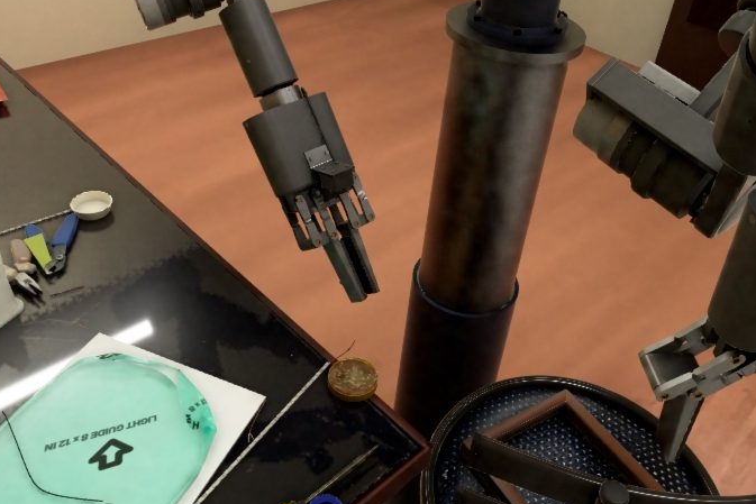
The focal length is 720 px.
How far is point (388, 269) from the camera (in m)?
2.406
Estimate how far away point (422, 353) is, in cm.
120.3
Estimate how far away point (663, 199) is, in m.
0.576
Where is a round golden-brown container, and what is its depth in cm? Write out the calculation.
Pixel: (349, 372)
Edges: (328, 379), (378, 379)
Size in pixels = 378 − 328 = 50 px
True size ≈ 5.2 cm
Distance = focal length × true size / size in pixels = 720 × 5.2 / 50 = 74.9 cm
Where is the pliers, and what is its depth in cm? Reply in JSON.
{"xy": [27, 269], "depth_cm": 83.4}
